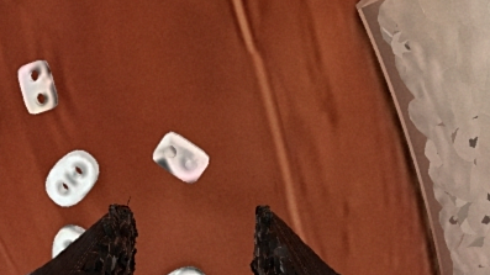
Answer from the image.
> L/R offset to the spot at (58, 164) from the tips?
Probably 4.9 cm to the left.
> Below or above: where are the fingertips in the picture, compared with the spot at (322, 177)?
In the picture, the fingertips are below the spot at (322, 177).
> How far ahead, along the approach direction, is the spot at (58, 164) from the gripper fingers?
Around 2.9 cm to go.
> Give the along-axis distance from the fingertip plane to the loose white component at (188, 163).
Estimated 3.3 cm.
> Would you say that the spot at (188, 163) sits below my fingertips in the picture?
No.
